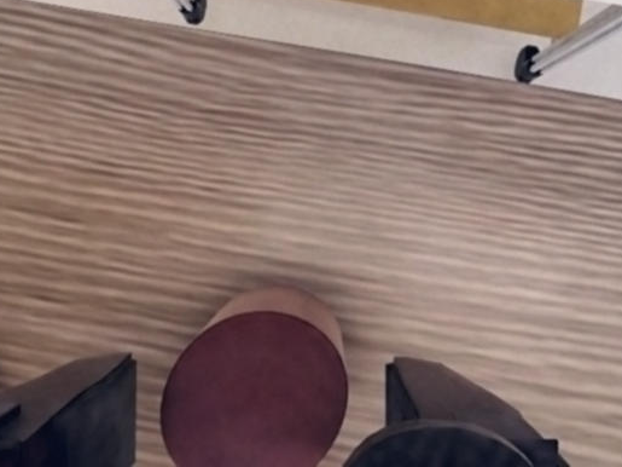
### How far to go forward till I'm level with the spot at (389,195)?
Roughly 4.1 cm.

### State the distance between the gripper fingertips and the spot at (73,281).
7.2 cm, roughly.

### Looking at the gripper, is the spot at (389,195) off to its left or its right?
My answer: right.

